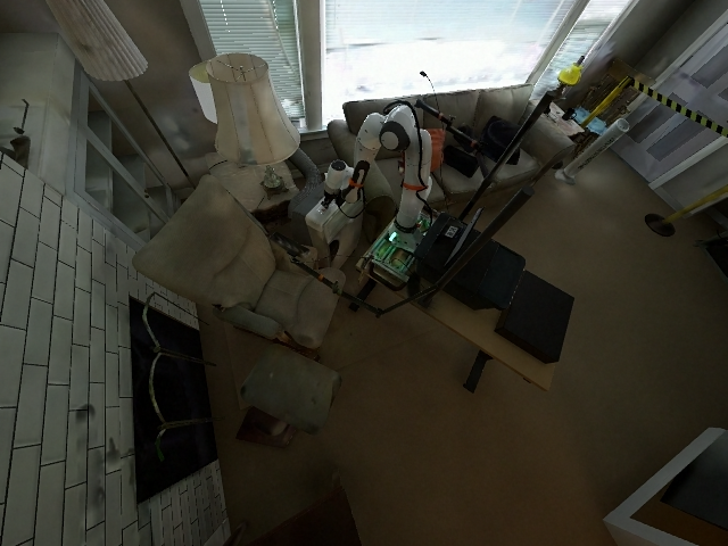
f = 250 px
Estimate, in the real 3D scene, the distance from the black box at (x=538, y=336) to the floor lamp at (x=99, y=30). Answer in a sentence.
It's about 2.52m.
What's the range from the camera to the black box at (x=538, y=336)? Tell me briefly.
About 1.27m from the camera.
What is the distance between the camera and the floor lamp at (x=99, y=30)? Answer in a sentence.
I'd say 1.12m.
which is deeper the armchair at (x=265, y=295) or the footstool at (x=294, y=397)
Answer in a sentence.
The armchair lies farther out.
Is pixel (x=228, y=336) set back farther from the camera than pixel (x=491, y=295)? (Y/N)
Y
Could you estimate how far pixel (x=11, y=205) is from the camera? Tell me briefly.
About 0.79m from the camera.
